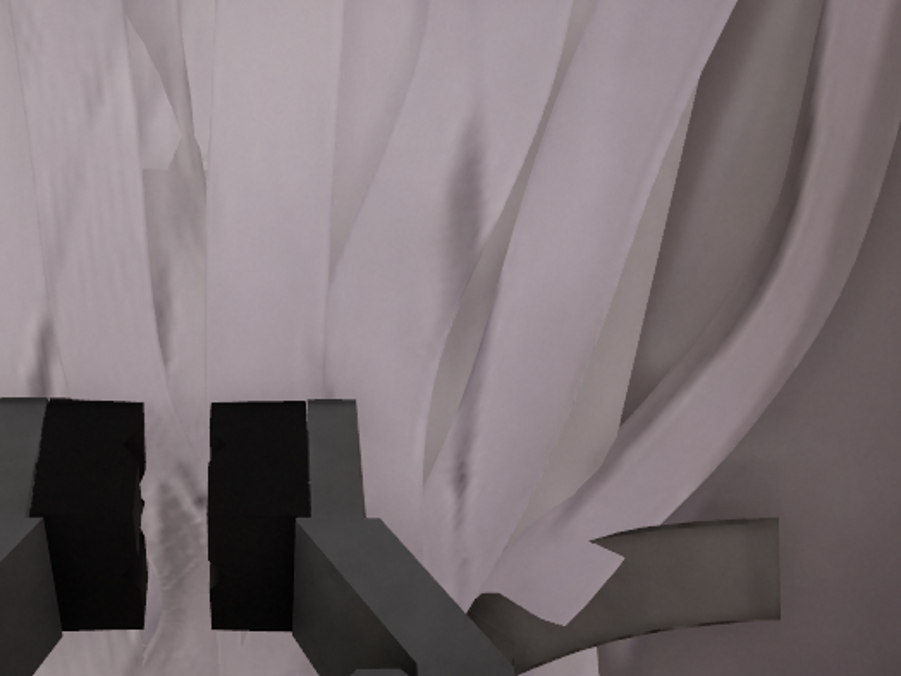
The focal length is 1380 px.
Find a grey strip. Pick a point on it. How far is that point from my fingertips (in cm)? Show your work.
Where the fingertips would meet: at (181, 431), depth ~ 14.5 cm
Grey strip: at (645, 583), depth ~ 15.2 cm
Ahead = object depth - fingertip depth = 15.2 - 14.5 = 0.7 cm
Right of the fingertips ~ 5.1 cm
Down from the fingertips ~ 1.7 cm
Straight-line distance = sqrt(ahead**2 + right**2 + down**2) = sqrt(0.7**2 + 5.1**2 + 1.7**2) = 5.4 cm
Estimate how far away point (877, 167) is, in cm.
14.2
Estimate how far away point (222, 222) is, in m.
0.13
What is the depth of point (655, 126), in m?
0.13
